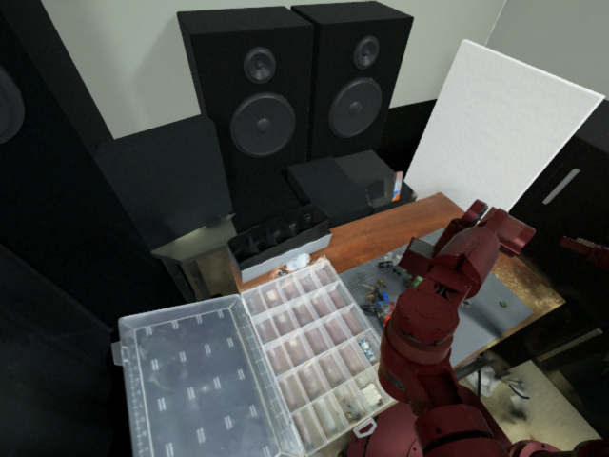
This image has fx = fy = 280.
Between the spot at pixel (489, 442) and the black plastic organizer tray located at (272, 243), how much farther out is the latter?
Just about 515 millimeters.

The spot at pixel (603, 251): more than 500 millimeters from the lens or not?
yes

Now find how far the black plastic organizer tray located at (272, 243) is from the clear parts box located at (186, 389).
I get 372 millimeters.

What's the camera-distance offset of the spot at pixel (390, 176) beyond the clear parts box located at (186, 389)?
661 millimeters behind.

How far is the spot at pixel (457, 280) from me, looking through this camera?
Roughly 353 millimeters from the viewpoint.

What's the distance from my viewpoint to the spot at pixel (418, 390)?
Looks like 289 millimeters.

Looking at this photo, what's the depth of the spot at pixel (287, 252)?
Close to 730 millimeters.

